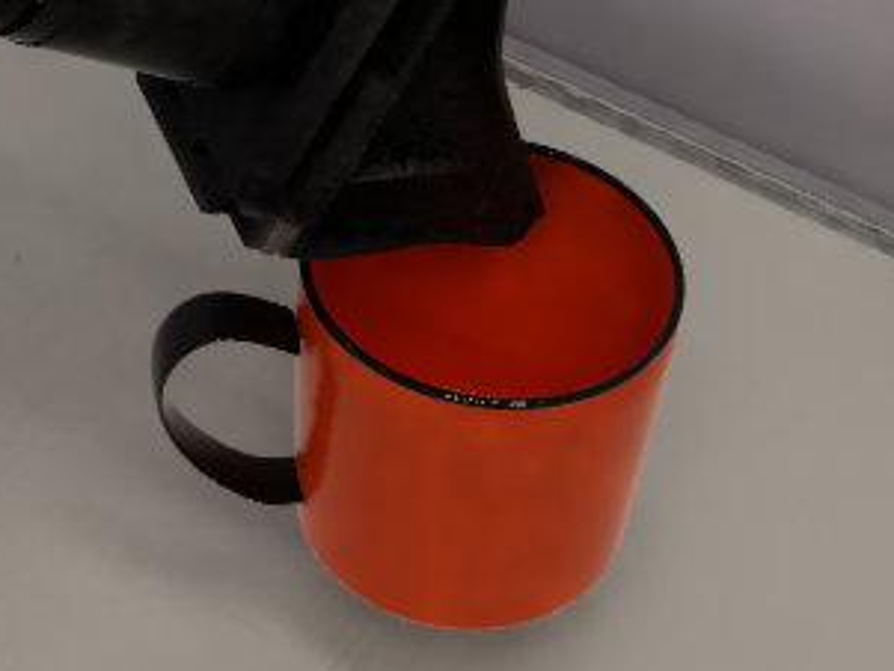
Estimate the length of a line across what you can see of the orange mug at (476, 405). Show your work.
Real span ≈ 11.2 cm
Opposite edges: (267, 504), (682, 308)
Span in pixels = √((682 - 267)² + (504 - 308)²) = 459 px
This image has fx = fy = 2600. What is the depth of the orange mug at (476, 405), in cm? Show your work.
Depth = focal length × real span / span in pixels = 2600 × 11.2 / 459 = 63.4 cm
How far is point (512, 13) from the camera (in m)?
0.856
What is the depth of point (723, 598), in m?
0.711
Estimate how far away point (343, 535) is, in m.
0.624
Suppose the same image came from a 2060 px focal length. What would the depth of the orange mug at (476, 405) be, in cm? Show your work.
Depth = focal length × real span / span in pixels = 2060 × 11.2 / 459 = 50.3 cm
